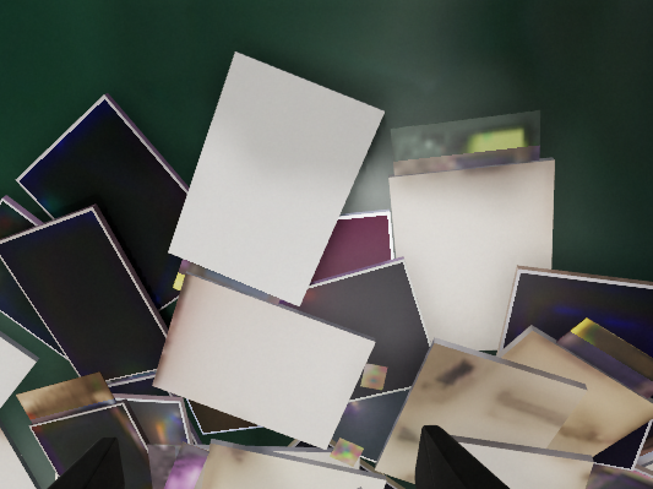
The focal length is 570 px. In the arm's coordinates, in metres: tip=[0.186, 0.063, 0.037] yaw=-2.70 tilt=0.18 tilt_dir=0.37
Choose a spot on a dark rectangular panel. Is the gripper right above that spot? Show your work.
Dark rectangular panel: at (162, 423)
Going straight down, the gripper lands at: (310, 275)
Error right in the picture ≈ -0.053 m
Error up in the picture ≈ -0.068 m
Picture right, in the arm's axes = (cos(yaw), sin(yaw)) = (cos(-2.70), sin(-2.70)) = (-0.904, -0.427)
Picture up, in the arm's axes = (-sin(yaw), cos(yaw)) = (0.427, -0.904)
Move = error right × picture right + error up × picture up = -0.053 × (-0.904, -0.427) + (-0.068) × (0.427, -0.904) = (0.019, 0.084) m
Goal = tip + move = (0.186, 0.063) + (0.019, 0.084) = (0.205, 0.147) m
Distance to move = √(0.019² + 0.084²) = 0.086 m
Lined up (within 0.02 m)? 0.086 ≥ 0.02, so no
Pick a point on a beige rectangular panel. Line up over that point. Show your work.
Beige rectangular panel: at (489, 382)
Going straight down, the gripper lands at: (310, 275)
Error right in the picture ≈ 0.054 m
Error up in the picture ≈ -0.024 m
Picture right, in the arm's axes = (cos(yaw), sin(yaw)) = (cos(-2.70), sin(-2.70)) = (-0.904, -0.427)
Picture up, in the arm's axes = (-sin(yaw), cos(yaw)) = (0.427, -0.904)
Move = error right × picture right + error up × picture up = 0.054 × (-0.904, -0.427) + (-0.024) × (0.427, -0.904) = (-0.059, -0.001) m
Goal = tip + move = (0.186, 0.063) + (-0.059, -0.001) = (0.127, 0.062) m
Distance to move = √((-0.059)² + (-0.001)²) = 0.059 m
Lined up before moving (within 0.02 m)? 0.059 ≥ 0.02, so no
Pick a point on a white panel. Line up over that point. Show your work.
White panel: at (239, 189)
Going straight down, the gripper lands at: (310, 275)
Error right in the picture ≈ -0.022 m
Error up in the picture ≈ 0.025 m
Picture right, in the arm's axes = (cos(yaw), sin(yaw)) = (cos(-2.70), sin(-2.70)) = (-0.904, -0.427)
Picture up, in the arm's axes = (-sin(yaw), cos(yaw)) = (0.427, -0.904)
Move = error right × picture right + error up × picture up = -0.022 × (-0.904, -0.427) + 0.025 × (0.427, -0.904) = (0.031, -0.013) m
Goal = tip + move = (0.186, 0.063) + (0.031, -0.013) = (0.217, 0.050) m
Distance to move = √(0.031² + (-0.013)²) = 0.034 m
Lined up before moving (within 0.02 m)? 0.034 ≥ 0.02, so no
